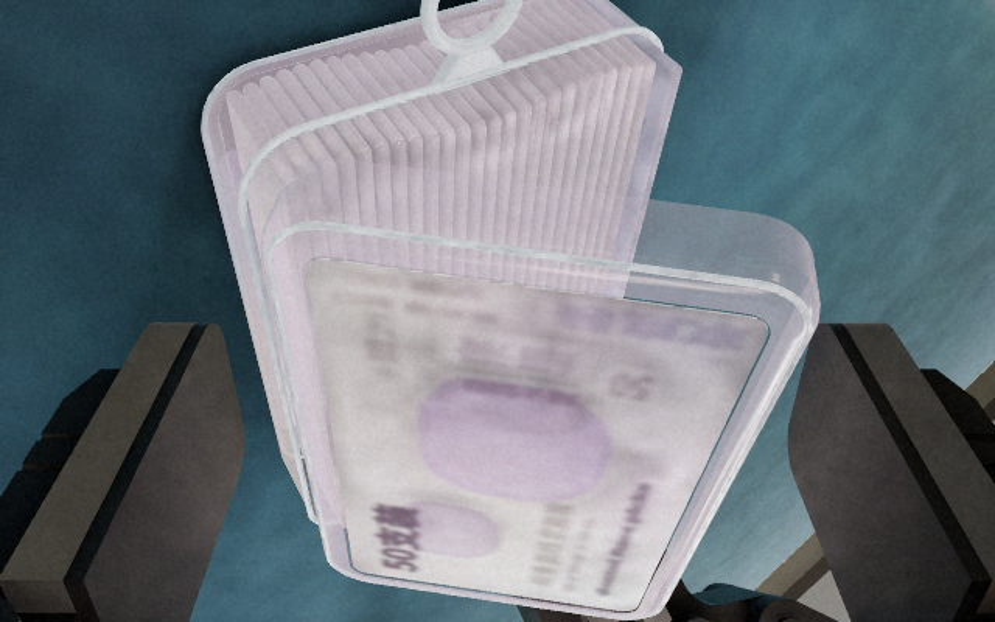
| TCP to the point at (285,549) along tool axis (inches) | 1.7 |
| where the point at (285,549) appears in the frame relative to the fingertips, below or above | below |
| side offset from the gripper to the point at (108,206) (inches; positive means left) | 2.0 |
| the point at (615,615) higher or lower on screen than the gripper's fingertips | lower |
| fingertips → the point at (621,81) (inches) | 1.5 |
